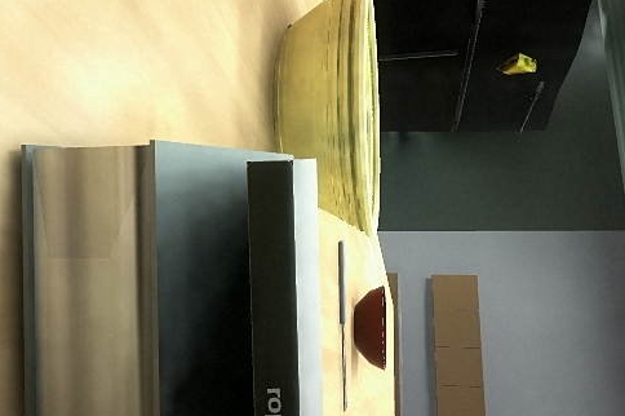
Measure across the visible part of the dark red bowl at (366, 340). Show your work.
True span ≈ 11.6 cm
Opposite edges: (369, 291), (369, 364)
Apparent span = 364 - 291 = 73 px
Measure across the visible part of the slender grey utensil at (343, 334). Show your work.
True span ≈ 22.8 cm
Opposite edges: (341, 240), (345, 412)
Apparent span = sqrt((345 - 341)^2 + (412 - 240)^2) = 172 px
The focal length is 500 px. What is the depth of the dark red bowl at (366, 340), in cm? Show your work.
Depth = focal length * true span / apparent span = 500 * 11.6 / 73 = 79.5 cm
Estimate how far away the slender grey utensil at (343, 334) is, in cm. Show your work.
Depth = focal length * true span / apparent span = 500 * 22.8 / 172 = 66.3 cm
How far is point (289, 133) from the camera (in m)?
0.34
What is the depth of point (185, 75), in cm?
21.4
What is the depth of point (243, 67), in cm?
29.2
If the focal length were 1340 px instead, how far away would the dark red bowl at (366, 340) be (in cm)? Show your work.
Depth = focal length * true span / apparent span = 1340 * 11.6 / 73 = 212.9 cm
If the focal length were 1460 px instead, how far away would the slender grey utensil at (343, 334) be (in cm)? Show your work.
Depth = focal length * true span / apparent span = 1460 * 22.8 / 172 = 193.5 cm
